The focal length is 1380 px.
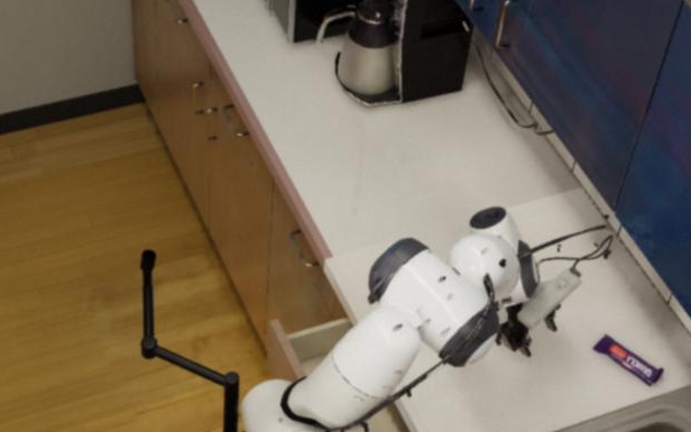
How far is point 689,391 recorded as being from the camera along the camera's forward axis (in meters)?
2.717

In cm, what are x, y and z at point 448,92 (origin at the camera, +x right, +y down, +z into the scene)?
(24.2, -29.1, 324.7)

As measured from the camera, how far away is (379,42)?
10.237ft

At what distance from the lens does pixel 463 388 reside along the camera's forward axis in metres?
2.685

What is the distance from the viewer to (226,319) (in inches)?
151.39

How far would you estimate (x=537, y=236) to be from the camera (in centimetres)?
297.2

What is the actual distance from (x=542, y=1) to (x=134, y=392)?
1.830 meters

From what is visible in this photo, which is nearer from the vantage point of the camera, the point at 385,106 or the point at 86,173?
the point at 385,106

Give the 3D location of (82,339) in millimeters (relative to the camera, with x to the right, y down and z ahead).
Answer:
(-715, 336, 3761)

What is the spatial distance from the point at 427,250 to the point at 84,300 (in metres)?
1.979

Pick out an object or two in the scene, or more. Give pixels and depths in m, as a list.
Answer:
- purple granola bar (653, 376): 2.722 m
- coffee carafe (364, 60): 3.148 m
- low cabinet door (187, 99): 3.756 m

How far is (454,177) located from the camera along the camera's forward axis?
307.1 centimetres

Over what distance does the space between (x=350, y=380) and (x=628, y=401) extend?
0.887 metres

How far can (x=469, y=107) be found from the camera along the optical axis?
323.2 cm

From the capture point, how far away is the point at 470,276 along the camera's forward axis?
6.810 feet

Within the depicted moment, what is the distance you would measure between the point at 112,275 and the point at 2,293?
30.5 cm

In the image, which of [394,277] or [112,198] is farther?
[112,198]

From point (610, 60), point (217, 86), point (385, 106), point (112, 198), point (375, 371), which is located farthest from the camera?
point (112, 198)
